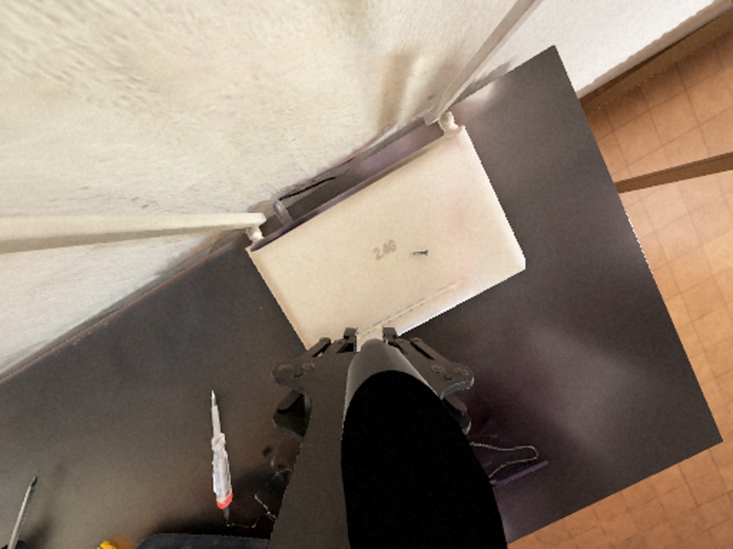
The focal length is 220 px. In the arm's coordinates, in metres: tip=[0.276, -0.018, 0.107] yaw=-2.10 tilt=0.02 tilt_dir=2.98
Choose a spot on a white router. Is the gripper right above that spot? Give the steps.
White router: pixel (403, 289)
Going straight down, the gripper lands at: (369, 329)
Gap right in the image ≈ 0.027 m
Gap up in the image ≈ 0.035 m
Image right, in the arm's axes = (cos(yaw), sin(yaw)) = (cos(-2.10), sin(-2.10)) = (-0.505, -0.863)
Image up, in the arm's axes = (-sin(yaw), cos(yaw)) = (0.863, -0.505)
Move = gap right · image right + gap up · image up = 0.027 · (-0.505, -0.863) + 0.035 · (0.863, -0.505) = (0.017, -0.041) m
New position = tip + move = (0.276, -0.018) + (0.017, -0.041) = (0.293, -0.059) m
Length of the move = √(0.017² + (-0.041)²) = 0.044 m
Lined up (within 0.02 m)? 0.044 ≥ 0.02, so no
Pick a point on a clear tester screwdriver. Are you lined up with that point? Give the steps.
Clear tester screwdriver: pixel (225, 482)
Going straight down, the gripper lands at: (369, 329)
Gap right in the image ≈ -0.152 m
Gap up in the image ≈ -0.179 m
Image right, in the arm's axes = (cos(yaw), sin(yaw)) = (cos(-2.10), sin(-2.10)) = (-0.505, -0.863)
Image up, in the arm's axes = (-sin(yaw), cos(yaw)) = (0.863, -0.505)
Move = gap right · image right + gap up · image up = -0.152 · (-0.505, -0.863) + (-0.179) · (0.863, -0.505) = (-0.078, 0.222) m
New position = tip + move = (0.276, -0.018) + (-0.078, 0.222) = (0.198, 0.204) m
Length of the move = √((-0.078)² + 0.222²) = 0.235 m
Lined up (within 0.02 m)? 0.235 ≥ 0.02, so no
